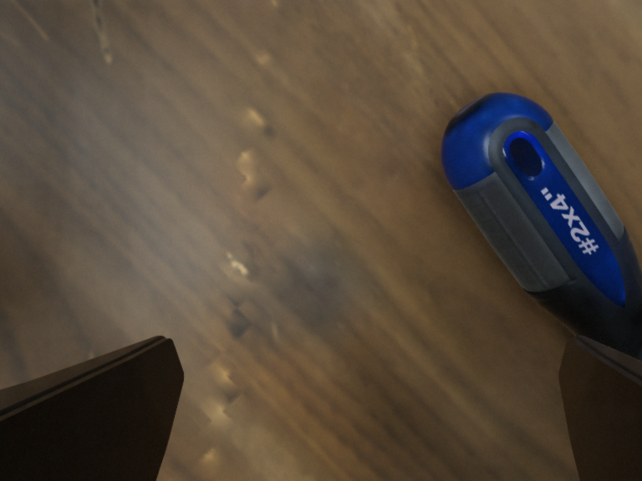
Fingertips to the spot at (331, 378), what's the distance? [mm] Answer: Distance is 96 mm.
Fingertips to the spot at (231, 220), what's the distance? [mm] Answer: Distance is 99 mm.
